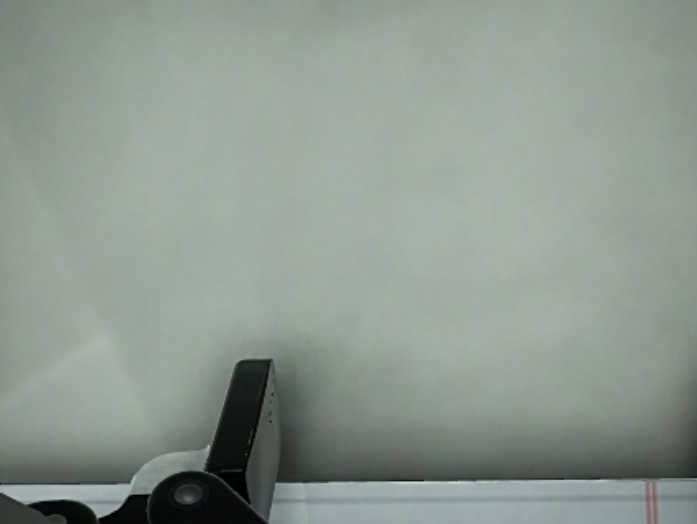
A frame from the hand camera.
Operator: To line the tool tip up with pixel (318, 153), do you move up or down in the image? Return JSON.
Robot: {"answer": "up"}
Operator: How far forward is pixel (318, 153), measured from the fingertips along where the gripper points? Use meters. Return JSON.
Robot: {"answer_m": 0.019}
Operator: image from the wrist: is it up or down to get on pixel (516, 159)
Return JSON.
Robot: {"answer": "up"}
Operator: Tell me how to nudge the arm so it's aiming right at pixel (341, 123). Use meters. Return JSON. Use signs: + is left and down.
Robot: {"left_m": 0.031, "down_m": -0.045}
